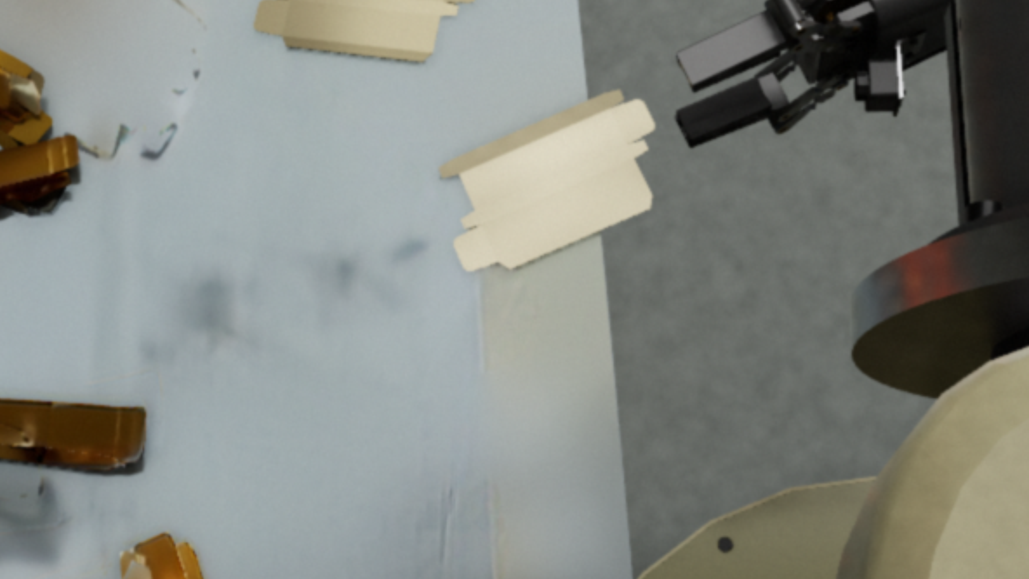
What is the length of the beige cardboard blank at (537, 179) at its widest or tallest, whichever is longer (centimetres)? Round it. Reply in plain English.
12 cm, roughly.
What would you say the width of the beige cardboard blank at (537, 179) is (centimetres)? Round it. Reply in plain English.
8 cm wide.
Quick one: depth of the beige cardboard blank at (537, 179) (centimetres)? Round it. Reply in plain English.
91 cm from the camera.
